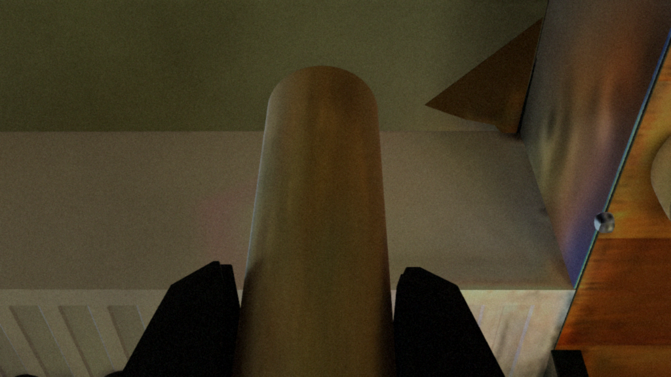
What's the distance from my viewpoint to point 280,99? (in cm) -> Point 280,99 is at a depth of 15.6 cm.
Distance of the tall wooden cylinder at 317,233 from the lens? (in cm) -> Measured from the camera, the tall wooden cylinder at 317,233 is 11.9 cm away.
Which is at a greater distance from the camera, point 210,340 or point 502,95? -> Of point 210,340 and point 502,95, the one sitting further away is point 502,95.
